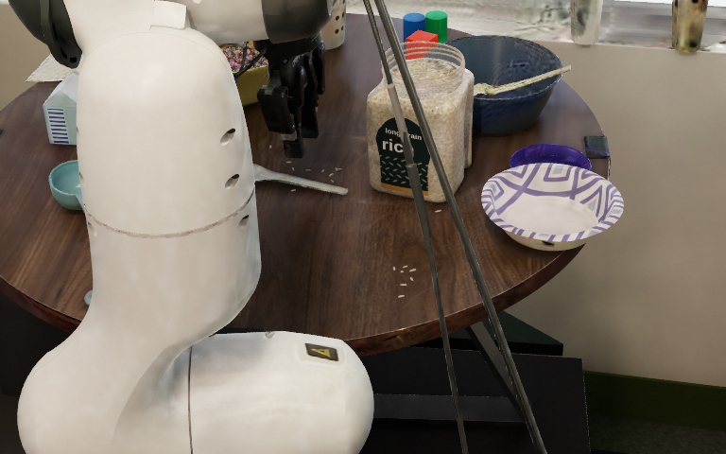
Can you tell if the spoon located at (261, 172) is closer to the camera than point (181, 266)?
no

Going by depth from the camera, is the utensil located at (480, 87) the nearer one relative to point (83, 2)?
no

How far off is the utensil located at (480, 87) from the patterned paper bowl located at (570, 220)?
26.1 cm

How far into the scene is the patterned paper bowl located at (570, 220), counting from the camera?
133.0 cm

